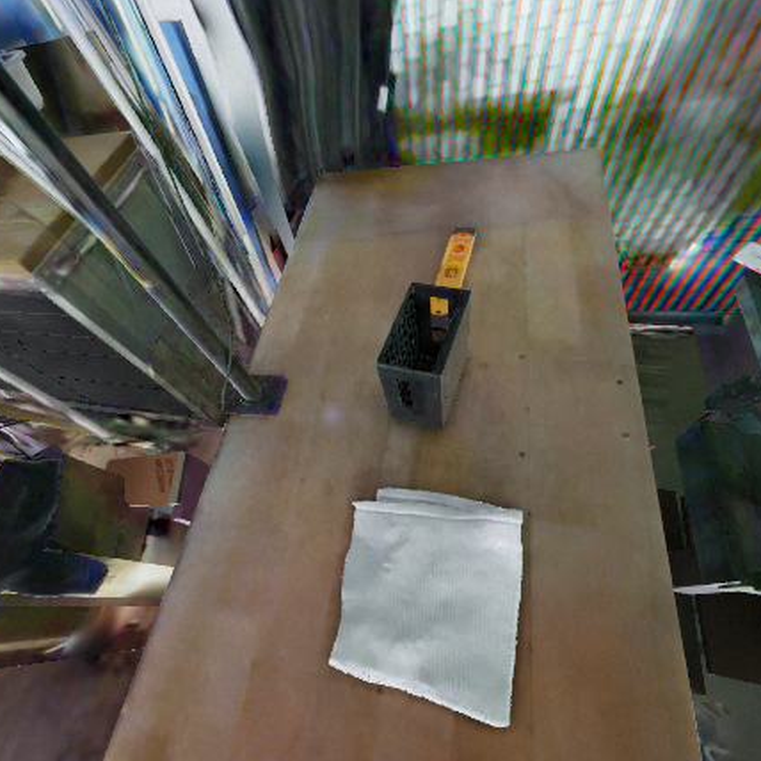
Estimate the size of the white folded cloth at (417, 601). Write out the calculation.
True size ≈ 19.5 cm
Endpoints: (341, 591), (517, 616)
Size in pixels = √((517 - 341)² + (616 - 591)²) = 178 px
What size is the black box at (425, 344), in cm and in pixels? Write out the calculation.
True size ≈ 18.5 cm
Endpoints: (401, 419), (445, 286)
Size in pixels = √((445 - 401)² + (419 - 286)²) = 140 px
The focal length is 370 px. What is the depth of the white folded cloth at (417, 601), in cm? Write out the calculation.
Distance = focal length × true size / size in pixels = 370 × 19.5 / 178 = 40.5 cm
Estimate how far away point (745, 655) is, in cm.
90.5
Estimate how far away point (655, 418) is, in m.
1.333
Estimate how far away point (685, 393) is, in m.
1.355
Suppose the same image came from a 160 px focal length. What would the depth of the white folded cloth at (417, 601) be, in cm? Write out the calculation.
Distance = focal length × true size / size in pixels = 160 × 19.5 / 178 = 17.5 cm
